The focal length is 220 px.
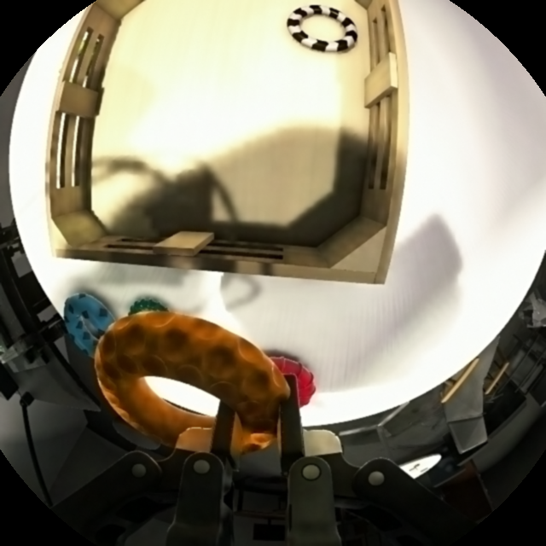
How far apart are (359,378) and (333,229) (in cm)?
18.9

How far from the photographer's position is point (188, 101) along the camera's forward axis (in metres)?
0.14

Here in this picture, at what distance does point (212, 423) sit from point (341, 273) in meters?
0.11

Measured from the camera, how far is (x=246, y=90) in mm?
135

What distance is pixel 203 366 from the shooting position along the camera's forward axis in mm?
58

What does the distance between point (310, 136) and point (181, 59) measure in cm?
13.9

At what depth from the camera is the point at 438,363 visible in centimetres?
24.0

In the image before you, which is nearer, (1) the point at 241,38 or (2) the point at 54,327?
(1) the point at 241,38

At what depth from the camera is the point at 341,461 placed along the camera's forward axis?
4.9 centimetres

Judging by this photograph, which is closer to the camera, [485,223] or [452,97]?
[452,97]

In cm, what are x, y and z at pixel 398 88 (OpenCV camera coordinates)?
(7.9, -11.6, 9.0)

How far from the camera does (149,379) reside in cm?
25.4

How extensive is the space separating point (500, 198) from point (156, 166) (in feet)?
1.21

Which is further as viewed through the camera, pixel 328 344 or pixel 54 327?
pixel 54 327

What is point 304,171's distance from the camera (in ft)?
0.52

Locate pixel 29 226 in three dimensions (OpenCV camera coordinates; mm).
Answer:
(-341, -65, 173)

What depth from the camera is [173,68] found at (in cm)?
12.2
